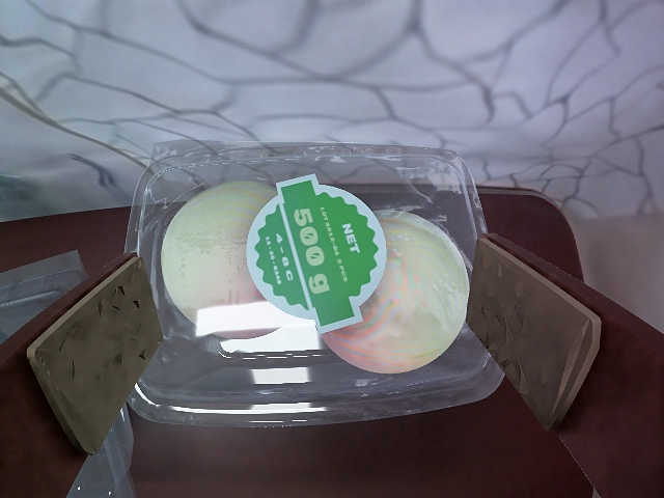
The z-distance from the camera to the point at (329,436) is 6.8 in.
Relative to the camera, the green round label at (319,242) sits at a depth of 4.7 in.
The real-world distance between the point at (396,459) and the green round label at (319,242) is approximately 5.7 in.
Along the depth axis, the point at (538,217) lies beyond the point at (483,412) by 1.8 in.
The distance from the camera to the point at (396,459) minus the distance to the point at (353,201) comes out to 1.8 in.
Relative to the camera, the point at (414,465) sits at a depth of 6.7 in.
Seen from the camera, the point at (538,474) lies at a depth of 6.6 in.
